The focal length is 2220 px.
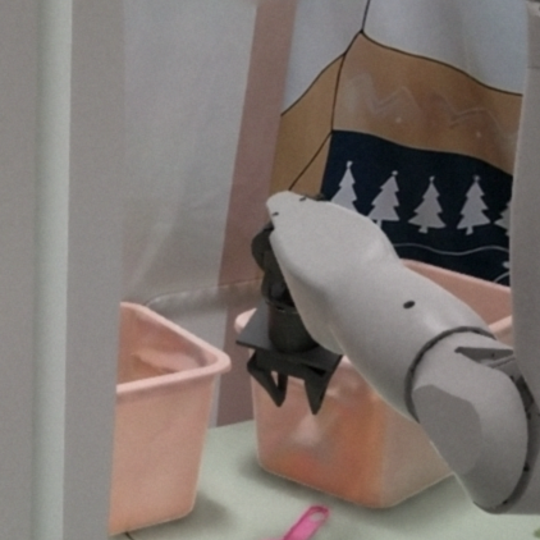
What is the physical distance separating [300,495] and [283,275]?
40.1 cm

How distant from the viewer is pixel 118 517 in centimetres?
224.5

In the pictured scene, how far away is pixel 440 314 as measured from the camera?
1.82m

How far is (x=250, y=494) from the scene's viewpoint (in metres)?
2.37

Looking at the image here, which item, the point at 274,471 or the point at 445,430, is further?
the point at 274,471

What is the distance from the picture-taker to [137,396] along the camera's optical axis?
86.74 inches

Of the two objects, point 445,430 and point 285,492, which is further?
point 285,492

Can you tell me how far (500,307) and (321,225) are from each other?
0.56 metres

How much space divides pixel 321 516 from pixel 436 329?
22.20 inches

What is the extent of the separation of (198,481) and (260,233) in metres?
0.43

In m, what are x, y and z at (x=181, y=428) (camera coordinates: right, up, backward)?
(-0.090, -0.160, -2.250)

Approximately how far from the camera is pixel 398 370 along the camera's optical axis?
1.81 m

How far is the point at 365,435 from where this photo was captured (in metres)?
2.31

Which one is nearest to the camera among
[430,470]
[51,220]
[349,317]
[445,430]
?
[51,220]

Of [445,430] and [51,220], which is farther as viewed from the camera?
[445,430]

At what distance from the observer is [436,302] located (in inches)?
72.31

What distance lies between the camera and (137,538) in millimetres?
2253

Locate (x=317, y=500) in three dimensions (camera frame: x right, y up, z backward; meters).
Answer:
(0.051, -0.245, -2.358)

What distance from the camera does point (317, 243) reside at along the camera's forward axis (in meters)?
1.98

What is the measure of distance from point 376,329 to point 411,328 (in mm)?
39

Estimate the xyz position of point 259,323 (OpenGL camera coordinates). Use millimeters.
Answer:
(-11, -52, -2179)

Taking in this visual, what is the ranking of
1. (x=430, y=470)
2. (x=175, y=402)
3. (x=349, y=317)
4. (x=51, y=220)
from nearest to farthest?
(x=51, y=220)
(x=349, y=317)
(x=175, y=402)
(x=430, y=470)

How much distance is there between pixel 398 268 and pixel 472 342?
150 mm
